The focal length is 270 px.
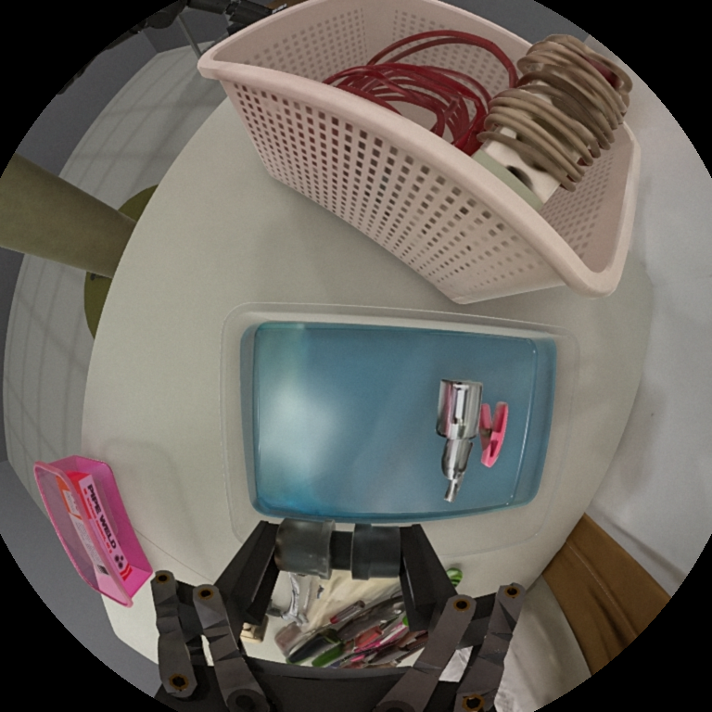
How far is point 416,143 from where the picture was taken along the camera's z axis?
77 mm

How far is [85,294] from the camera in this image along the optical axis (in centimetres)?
59.4

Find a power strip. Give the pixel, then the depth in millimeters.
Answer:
[533, 148], 106 millimeters

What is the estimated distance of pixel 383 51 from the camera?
13.5 centimetres

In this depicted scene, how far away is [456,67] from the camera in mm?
134

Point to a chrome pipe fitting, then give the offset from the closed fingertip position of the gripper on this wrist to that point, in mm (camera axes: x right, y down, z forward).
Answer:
[460,416], offset (78, -58, 44)

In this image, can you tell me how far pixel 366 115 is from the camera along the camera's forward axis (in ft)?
0.251

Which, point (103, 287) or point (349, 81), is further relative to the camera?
point (103, 287)

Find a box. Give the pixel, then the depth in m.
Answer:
[117, 542], 0.171 m

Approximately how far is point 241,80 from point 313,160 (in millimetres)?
71

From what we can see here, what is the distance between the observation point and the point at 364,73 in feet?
0.449

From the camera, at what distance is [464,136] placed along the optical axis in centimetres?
15.2

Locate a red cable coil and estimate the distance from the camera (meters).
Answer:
[461, 126], 0.171 meters

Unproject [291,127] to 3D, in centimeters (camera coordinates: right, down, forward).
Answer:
(-3.7, -13.2, 11.6)

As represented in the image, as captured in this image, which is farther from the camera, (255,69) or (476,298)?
(476,298)

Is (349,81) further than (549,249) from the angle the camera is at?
Yes

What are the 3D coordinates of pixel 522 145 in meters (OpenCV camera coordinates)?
(0.099, -0.125, 0.107)

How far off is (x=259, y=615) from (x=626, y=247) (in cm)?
23.0

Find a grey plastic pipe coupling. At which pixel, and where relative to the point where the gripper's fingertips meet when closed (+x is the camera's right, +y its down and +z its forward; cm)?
(382, 551), offset (2.1, -0.9, -2.4)

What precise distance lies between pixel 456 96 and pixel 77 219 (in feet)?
1.996

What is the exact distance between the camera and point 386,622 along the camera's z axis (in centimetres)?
20.5

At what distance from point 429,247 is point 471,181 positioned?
0.078 meters
